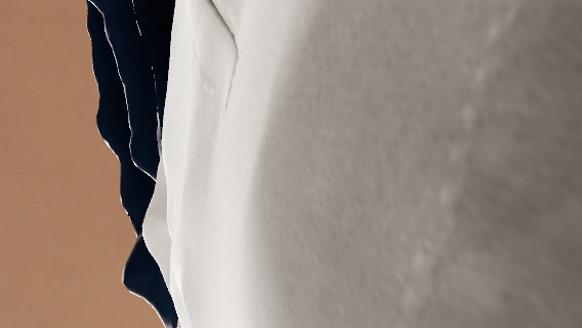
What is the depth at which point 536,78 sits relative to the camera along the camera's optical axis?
65 millimetres

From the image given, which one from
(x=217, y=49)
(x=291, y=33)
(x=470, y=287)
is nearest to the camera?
(x=470, y=287)

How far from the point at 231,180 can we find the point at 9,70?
74.7 cm

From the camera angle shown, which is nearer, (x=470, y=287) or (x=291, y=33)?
(x=470, y=287)

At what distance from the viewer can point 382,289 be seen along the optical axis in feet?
0.26

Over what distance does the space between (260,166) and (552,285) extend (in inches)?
2.27

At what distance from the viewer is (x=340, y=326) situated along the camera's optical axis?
88mm

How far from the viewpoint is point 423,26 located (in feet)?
0.26

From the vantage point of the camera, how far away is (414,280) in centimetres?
7.5

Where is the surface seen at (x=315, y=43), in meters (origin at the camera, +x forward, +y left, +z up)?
(0.103, -0.002, 0.011)

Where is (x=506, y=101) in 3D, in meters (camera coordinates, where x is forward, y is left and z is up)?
(0.067, -0.013, 0.004)

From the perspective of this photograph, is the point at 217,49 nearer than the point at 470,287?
No

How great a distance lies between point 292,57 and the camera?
0.361 ft

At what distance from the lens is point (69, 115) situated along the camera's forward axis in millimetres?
858

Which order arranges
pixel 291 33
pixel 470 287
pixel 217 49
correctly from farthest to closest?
pixel 217 49 → pixel 291 33 → pixel 470 287

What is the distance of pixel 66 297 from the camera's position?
86.6cm

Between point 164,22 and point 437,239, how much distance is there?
381 mm

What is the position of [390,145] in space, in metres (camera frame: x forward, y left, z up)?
(0.082, -0.007, 0.001)

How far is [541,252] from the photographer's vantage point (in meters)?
0.06

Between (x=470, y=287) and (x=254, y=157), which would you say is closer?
(x=470, y=287)

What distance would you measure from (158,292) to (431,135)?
396 mm

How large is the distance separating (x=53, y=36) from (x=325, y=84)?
781 millimetres

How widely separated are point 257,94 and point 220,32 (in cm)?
3.6
